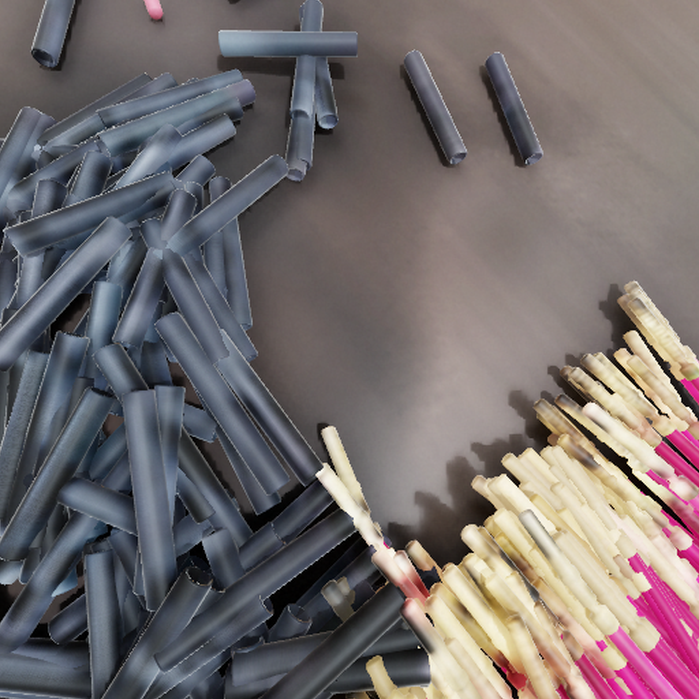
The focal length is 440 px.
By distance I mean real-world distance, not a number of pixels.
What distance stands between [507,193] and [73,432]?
3.04 inches

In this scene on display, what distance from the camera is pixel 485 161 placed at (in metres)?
0.081

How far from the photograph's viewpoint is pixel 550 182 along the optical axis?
0.082 metres

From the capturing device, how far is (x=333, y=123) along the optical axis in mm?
76

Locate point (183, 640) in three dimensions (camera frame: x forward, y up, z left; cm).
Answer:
(4.7, -3.1, 1.7)

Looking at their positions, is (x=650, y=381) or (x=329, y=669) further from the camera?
(x=650, y=381)

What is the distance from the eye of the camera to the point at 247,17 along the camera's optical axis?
8.3cm

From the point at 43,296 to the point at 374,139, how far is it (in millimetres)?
58

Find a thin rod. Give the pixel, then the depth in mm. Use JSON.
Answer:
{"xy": [466, 661], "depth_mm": 46}

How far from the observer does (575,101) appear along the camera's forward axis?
8.7 cm

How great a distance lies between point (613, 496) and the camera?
62 millimetres

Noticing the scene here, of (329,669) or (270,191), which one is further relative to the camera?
(270,191)

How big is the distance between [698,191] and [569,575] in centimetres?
8.1

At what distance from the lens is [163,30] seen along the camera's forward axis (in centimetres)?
8.0

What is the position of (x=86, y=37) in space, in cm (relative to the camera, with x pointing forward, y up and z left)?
(7.8, 5.4, 4.5)

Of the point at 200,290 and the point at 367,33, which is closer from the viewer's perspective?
the point at 200,290

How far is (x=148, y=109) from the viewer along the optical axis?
71 mm

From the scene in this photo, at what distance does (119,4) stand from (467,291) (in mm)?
81
